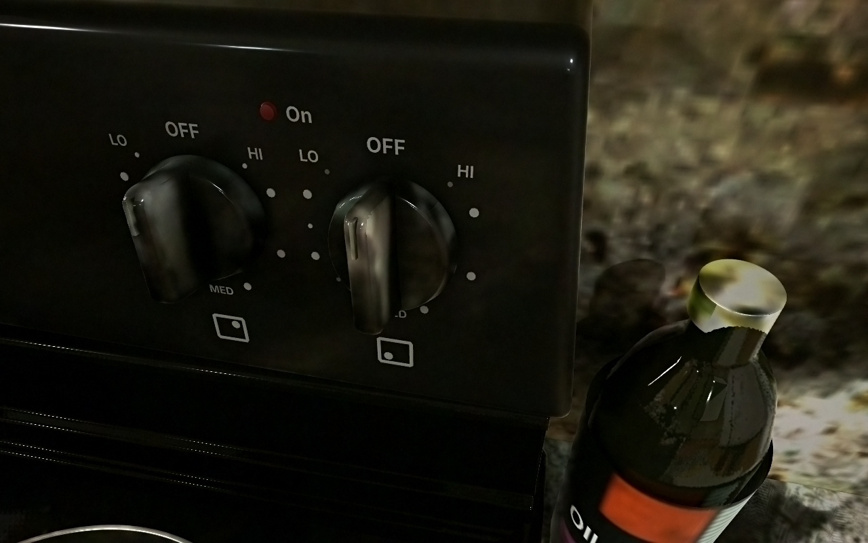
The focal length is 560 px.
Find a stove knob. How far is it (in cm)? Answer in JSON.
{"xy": [171, 211], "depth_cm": 18.9}
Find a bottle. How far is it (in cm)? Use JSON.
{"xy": [659, 416], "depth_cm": 23.7}
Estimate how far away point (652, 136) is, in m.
0.253
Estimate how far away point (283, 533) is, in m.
0.349
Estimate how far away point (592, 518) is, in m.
0.295
